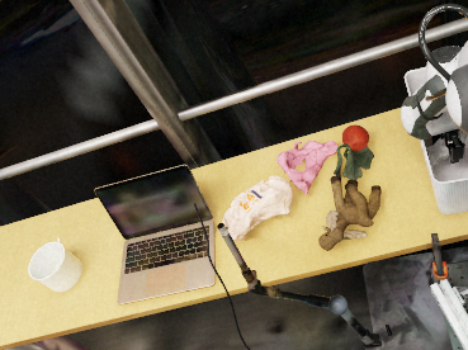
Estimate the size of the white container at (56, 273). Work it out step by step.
Real size ≈ 15.7 cm
Edges: (34, 253), (76, 281)
Size in pixels = √((76 - 34)² + (281 - 253)²) = 50 px
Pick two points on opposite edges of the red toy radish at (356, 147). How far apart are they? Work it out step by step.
Real size ≈ 16.2 cm
Edges: (348, 178), (362, 126)
Size in pixels = √((362 - 348)² + (178 - 126)²) = 54 px
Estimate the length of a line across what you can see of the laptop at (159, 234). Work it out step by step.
Real size ≈ 34.9 cm
Edges: (147, 173), (172, 295)
Size in pixels = √((172 - 147)² + (295 - 173)²) = 125 px
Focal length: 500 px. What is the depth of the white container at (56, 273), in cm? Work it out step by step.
Depth = focal length · real size / size in pixels = 500 · 15.7 / 50 = 157.0 cm
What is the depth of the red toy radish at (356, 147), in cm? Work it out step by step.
Depth = focal length · real size / size in pixels = 500 · 16.2 / 54 = 150.0 cm
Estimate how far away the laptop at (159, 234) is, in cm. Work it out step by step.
Depth = focal length · real size / size in pixels = 500 · 34.9 / 125 = 139.6 cm
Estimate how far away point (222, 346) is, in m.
2.07
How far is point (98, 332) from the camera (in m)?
2.31
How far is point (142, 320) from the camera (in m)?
2.27
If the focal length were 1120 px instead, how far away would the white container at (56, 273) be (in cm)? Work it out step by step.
Depth = focal length · real size / size in pixels = 1120 · 15.7 / 50 = 351.7 cm
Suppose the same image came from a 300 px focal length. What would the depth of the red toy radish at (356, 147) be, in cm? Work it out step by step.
Depth = focal length · real size / size in pixels = 300 · 16.2 / 54 = 90.0 cm
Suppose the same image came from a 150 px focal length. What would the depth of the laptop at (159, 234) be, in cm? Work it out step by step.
Depth = focal length · real size / size in pixels = 150 · 34.9 / 125 = 41.9 cm
